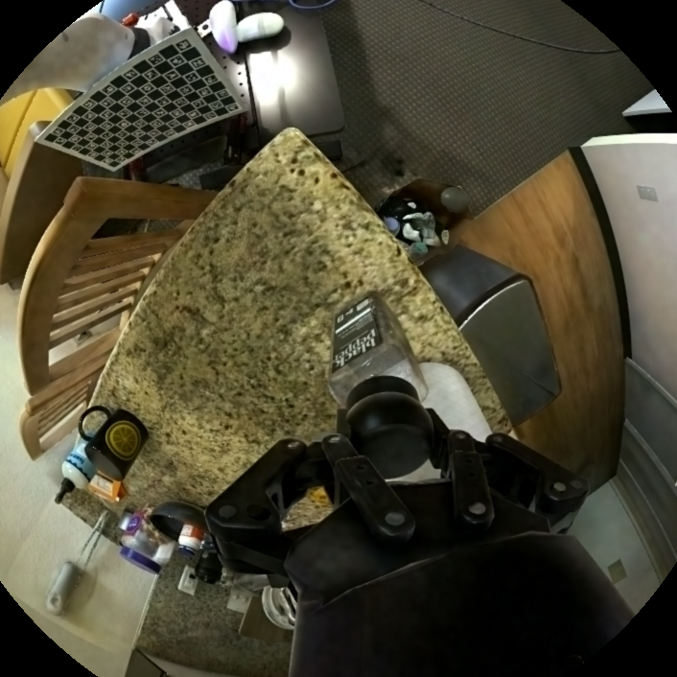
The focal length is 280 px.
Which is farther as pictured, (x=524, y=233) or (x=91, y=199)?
(x=524, y=233)

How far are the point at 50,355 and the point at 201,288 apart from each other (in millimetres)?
1162

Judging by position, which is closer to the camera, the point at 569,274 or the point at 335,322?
the point at 335,322

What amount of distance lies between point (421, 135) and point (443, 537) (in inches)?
51.54

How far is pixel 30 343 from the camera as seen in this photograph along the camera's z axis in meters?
0.259

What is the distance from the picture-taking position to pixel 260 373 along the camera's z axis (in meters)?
0.328

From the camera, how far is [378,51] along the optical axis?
2.484 ft

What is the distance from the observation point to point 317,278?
0.899 ft

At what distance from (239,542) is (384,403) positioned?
0.094 m

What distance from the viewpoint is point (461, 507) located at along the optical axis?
0.221 ft

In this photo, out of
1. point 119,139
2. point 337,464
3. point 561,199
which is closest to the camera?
point 337,464

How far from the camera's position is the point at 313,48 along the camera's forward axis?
306 millimetres

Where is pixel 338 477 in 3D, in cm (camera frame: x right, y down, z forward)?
(0.0, 5.1, 9.5)

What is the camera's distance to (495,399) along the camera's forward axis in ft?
1.117

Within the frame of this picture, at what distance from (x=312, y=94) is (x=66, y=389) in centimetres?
79.8

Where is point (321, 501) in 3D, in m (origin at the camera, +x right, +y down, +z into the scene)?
(-0.026, 0.265, 0.404)

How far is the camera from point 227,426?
1.223ft
